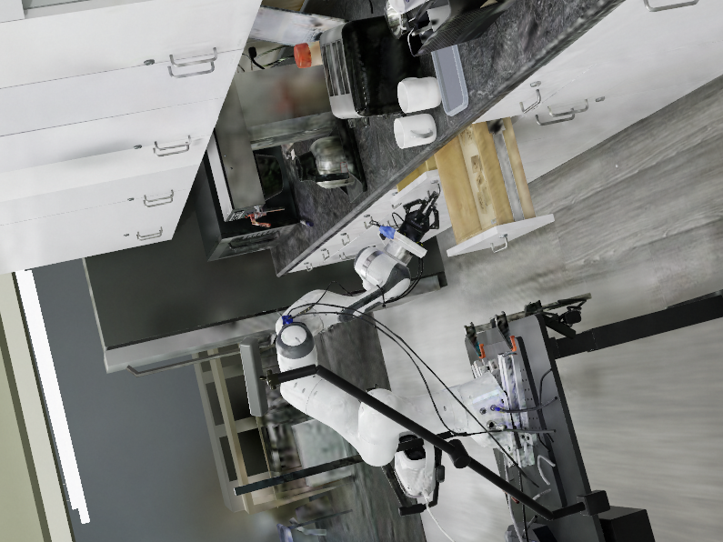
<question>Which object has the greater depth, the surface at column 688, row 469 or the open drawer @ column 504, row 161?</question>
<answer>The surface at column 688, row 469</answer>
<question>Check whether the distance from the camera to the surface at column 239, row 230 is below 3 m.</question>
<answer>No</answer>
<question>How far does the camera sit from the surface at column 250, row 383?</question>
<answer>2.26 m</answer>
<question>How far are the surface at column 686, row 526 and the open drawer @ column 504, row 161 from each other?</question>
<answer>1.74 m</answer>
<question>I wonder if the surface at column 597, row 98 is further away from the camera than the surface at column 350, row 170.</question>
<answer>No</answer>
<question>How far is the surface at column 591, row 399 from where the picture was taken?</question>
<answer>4.31 m</answer>
